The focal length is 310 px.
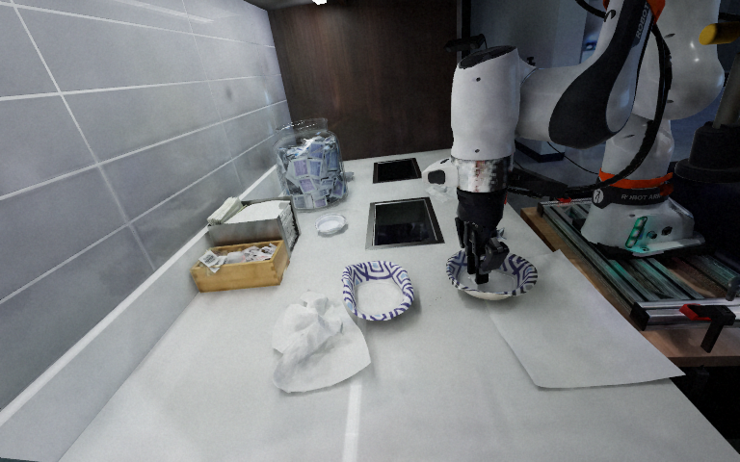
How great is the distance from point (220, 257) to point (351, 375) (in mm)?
414

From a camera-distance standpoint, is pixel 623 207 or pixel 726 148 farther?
pixel 623 207

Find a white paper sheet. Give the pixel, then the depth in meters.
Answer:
[569,343], 0.436 meters

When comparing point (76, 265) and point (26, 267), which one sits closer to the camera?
point (26, 267)

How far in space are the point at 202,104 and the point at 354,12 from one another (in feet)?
2.588

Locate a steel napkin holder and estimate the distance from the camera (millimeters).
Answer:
[230,235], 710 millimeters

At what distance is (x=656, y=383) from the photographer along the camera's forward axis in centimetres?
37.2

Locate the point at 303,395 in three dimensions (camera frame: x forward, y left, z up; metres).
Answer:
(0.421, 0.090, -0.223)

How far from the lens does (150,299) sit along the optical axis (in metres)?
0.542

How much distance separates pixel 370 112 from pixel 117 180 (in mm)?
1065

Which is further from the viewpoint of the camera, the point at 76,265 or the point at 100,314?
the point at 100,314

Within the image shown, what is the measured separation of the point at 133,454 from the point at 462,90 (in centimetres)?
61.1

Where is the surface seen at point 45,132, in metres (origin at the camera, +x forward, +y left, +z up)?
(0.412, 0.431, 0.131)

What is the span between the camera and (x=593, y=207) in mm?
729

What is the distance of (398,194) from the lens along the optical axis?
1019mm

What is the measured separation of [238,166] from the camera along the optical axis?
90.8 cm

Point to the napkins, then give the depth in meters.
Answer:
[229, 208], 0.759 meters

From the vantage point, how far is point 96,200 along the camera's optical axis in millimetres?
474

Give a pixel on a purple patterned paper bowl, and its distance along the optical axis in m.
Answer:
[381,293], 0.587 m

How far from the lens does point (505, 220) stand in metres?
0.771

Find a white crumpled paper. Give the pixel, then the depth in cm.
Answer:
(309,361), 46.2 cm

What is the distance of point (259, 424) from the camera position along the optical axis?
39.2cm
